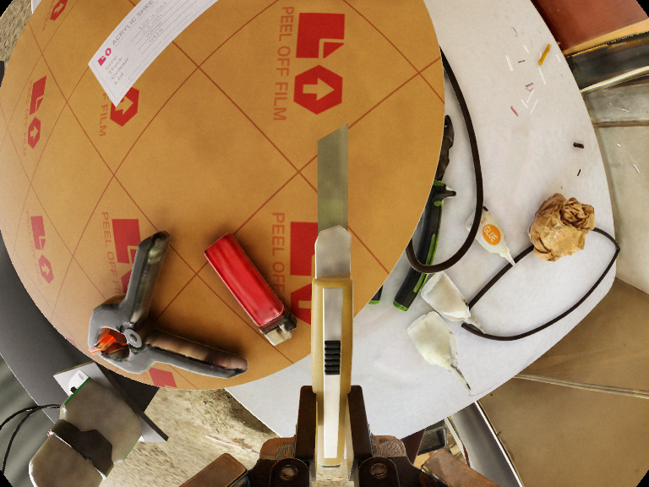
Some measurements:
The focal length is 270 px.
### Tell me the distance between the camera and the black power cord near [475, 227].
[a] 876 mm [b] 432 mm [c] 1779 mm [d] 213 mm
d

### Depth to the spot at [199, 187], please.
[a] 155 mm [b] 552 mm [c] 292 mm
a

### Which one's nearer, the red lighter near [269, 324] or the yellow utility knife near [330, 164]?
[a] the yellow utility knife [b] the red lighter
a

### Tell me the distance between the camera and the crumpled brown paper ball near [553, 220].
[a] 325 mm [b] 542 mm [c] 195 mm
c

